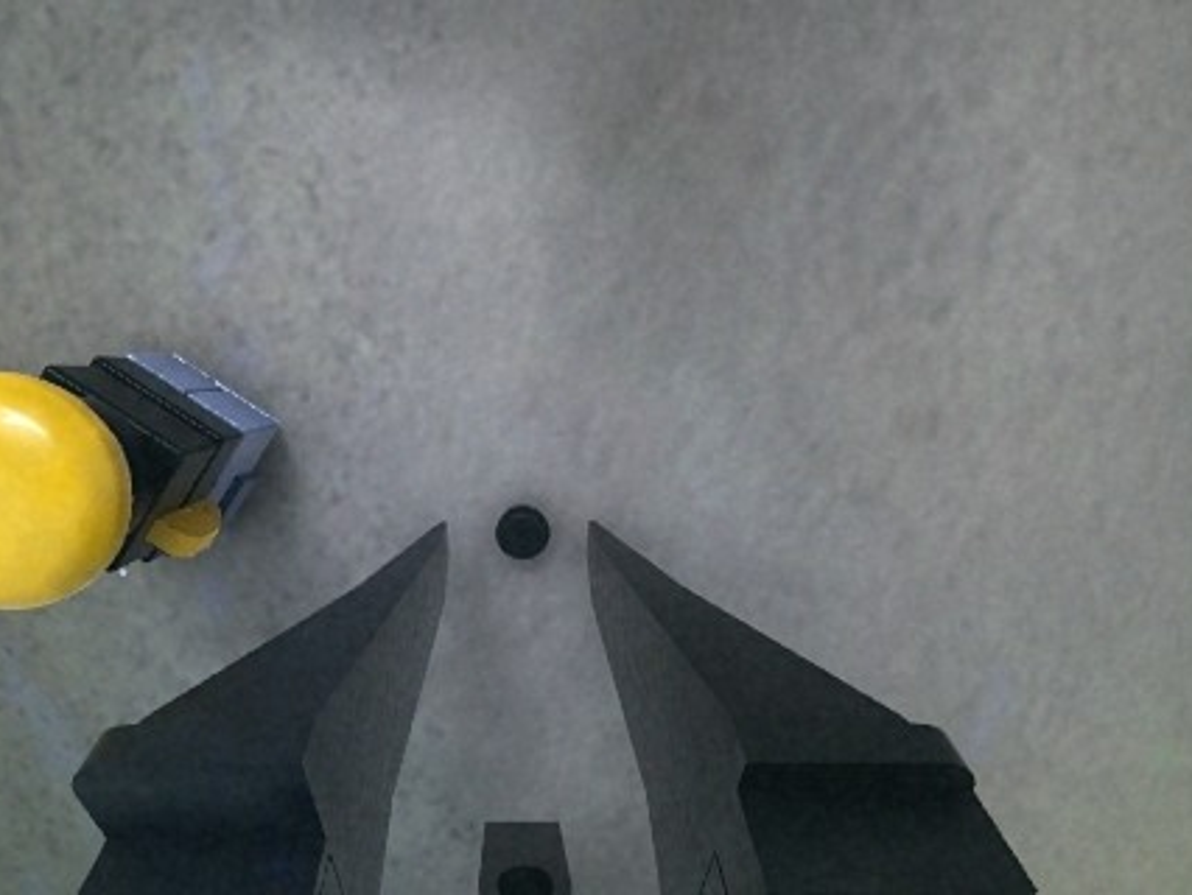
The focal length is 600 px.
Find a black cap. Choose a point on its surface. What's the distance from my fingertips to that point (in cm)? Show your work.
Where the fingertips would meet: at (517, 531), depth ~ 15.0 cm
Black cap: at (527, 530), depth ~ 15.9 cm
Ahead = object depth - fingertip depth = 15.9 - 15.0 = 0.9 cm
Right of the fingertips ~ 0.3 cm
Down from the fingertips ~ 0.1 cm
Straight-line distance = sqrt(ahead**2 + right**2 + down**2) = sqrt(0.9**2 + 0.3**2 + 0.1**2) = 1.0 cm
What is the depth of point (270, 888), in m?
0.074
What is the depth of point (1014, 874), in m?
0.066
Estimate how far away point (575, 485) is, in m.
0.165
